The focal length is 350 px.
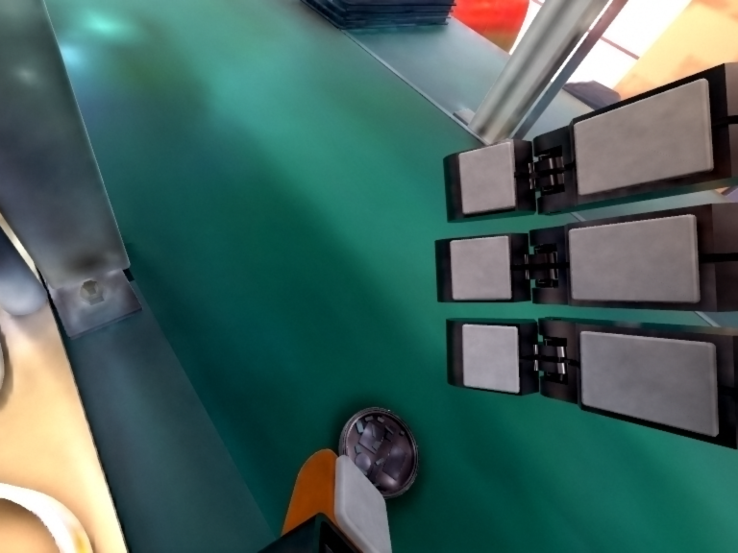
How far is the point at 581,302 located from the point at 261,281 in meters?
0.163

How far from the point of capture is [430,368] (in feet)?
0.719

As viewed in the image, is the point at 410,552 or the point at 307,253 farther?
the point at 307,253

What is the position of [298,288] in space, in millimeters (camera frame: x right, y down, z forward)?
(-47, 8, 218)

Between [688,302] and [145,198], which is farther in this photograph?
[145,198]

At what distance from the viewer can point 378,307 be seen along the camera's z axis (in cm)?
23.2

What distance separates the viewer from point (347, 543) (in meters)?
0.087

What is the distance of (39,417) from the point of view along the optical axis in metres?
0.129

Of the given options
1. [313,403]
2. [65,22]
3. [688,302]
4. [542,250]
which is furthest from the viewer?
[65,22]

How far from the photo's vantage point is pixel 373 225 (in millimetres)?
278

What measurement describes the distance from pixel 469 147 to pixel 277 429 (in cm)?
36.4

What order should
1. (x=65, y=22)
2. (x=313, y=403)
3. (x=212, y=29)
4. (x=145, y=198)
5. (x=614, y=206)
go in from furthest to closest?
(x=614, y=206) → (x=212, y=29) → (x=65, y=22) → (x=145, y=198) → (x=313, y=403)

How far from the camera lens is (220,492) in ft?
0.468

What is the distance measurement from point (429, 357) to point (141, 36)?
41.3 centimetres

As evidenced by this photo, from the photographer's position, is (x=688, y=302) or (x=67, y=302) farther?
(x=67, y=302)

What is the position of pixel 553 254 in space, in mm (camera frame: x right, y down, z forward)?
(73, -9, 151)

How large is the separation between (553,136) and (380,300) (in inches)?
5.19

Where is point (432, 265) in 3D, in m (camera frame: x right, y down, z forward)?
(0.046, -0.009, 0.274)

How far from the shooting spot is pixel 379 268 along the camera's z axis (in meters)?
0.253

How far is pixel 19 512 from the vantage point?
11.2cm

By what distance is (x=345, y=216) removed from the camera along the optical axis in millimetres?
273

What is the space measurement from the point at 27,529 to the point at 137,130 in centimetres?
25.6
